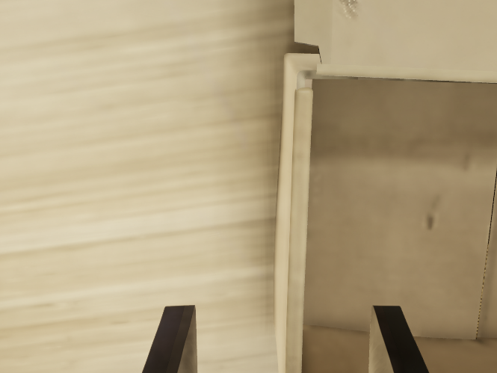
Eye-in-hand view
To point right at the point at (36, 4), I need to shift 125mm left and 83mm up.
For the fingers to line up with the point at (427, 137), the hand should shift 82mm right.
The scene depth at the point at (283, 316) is 244mm.
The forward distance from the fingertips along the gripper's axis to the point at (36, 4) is 184mm.
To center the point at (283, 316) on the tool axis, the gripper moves 3mm right and 45mm down.
